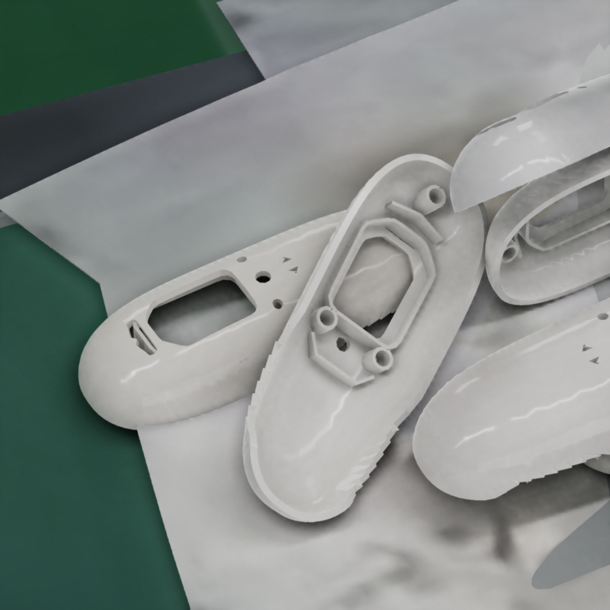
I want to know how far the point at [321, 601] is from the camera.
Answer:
539 mm
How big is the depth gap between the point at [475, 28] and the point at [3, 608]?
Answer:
117 mm
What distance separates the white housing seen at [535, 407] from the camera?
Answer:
539 mm
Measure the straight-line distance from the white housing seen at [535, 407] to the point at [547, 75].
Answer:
142 mm
